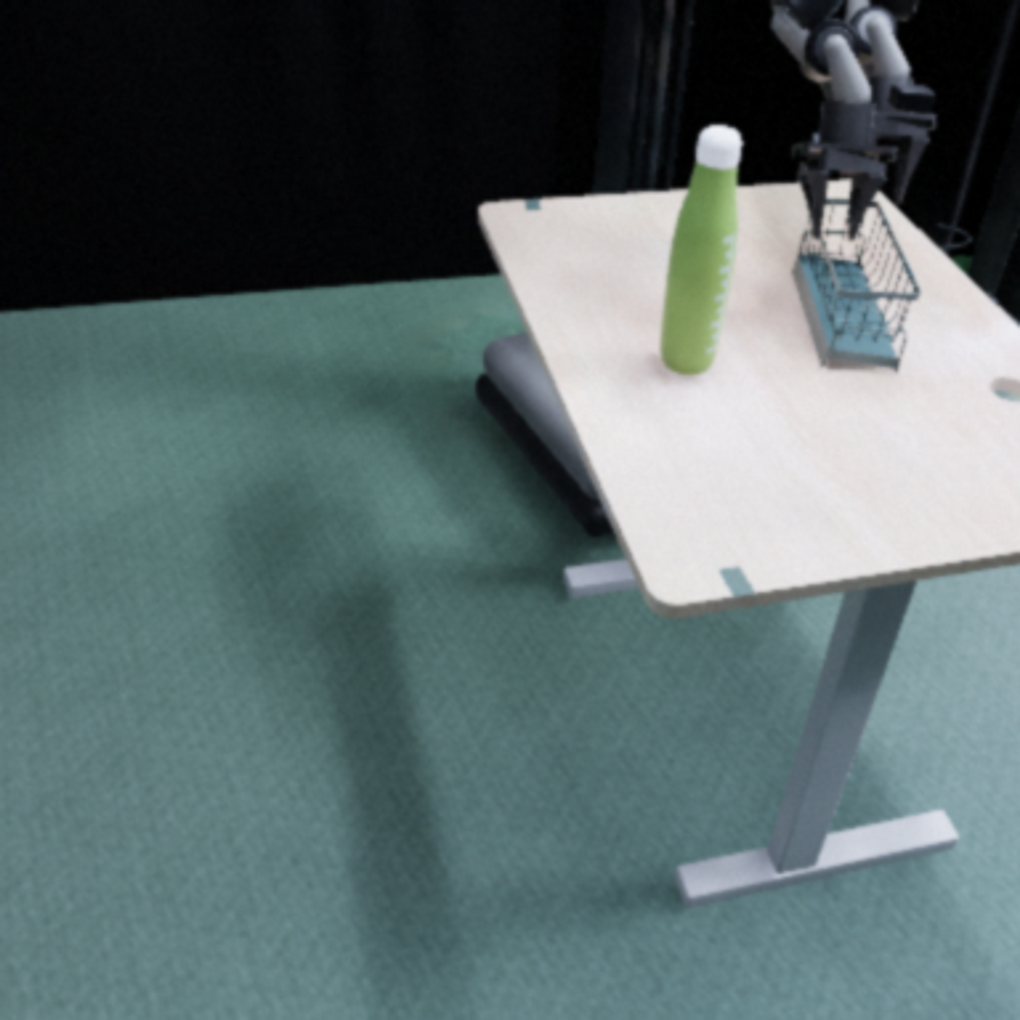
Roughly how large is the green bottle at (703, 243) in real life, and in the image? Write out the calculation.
Physical size: about 23.2 cm
Edge pixels: (685, 373), (715, 167)
Size in the image = sqrt((715 - 685)^2 + (373 - 167)^2) = 208 px
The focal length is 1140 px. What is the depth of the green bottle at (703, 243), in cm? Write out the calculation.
Distance from the camera = focal length * physical size / size in the image = 1140 * 23.2 / 208 = 127.2 cm
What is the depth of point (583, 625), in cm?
192.7
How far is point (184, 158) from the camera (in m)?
2.437
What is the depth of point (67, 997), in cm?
139.8
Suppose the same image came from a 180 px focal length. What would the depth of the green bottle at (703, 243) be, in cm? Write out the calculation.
Distance from the camera = focal length * physical size / size in the image = 180 * 23.2 / 208 = 20.1 cm
